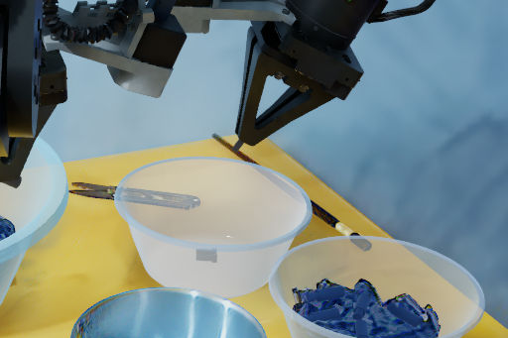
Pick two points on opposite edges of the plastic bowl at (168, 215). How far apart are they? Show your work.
True span ≈ 13.2 cm
Opposite edges: (116, 207), (292, 240)
Span in the image = √((292 − 116)² + (240 − 207)²) = 179 px
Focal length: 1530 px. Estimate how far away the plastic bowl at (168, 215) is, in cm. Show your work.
Depth = focal length × true span / span in the image = 1530 × 13.2 / 179 = 112.8 cm
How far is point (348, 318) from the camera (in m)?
1.065
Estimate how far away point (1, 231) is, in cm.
112.7
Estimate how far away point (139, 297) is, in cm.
102.4
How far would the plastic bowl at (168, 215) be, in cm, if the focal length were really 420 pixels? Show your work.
Depth = focal length × true span / span in the image = 420 × 13.2 / 179 = 31.0 cm
